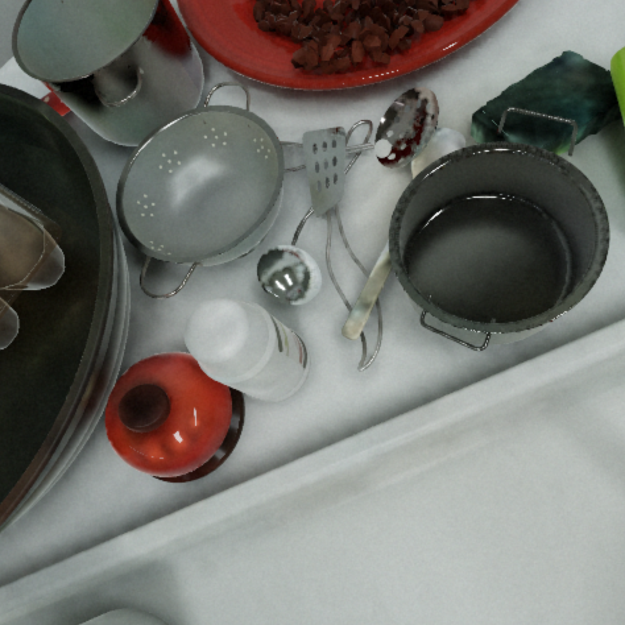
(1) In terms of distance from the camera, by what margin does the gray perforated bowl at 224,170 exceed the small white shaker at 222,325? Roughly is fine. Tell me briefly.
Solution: Around 10 cm, I think.
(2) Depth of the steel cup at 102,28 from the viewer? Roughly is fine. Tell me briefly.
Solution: I'd say 33 cm.
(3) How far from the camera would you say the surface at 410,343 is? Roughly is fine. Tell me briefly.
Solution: Depth: 23 cm.
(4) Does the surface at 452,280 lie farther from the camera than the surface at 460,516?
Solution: yes
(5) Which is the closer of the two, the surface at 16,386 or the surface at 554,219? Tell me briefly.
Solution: Should be the surface at 554,219.
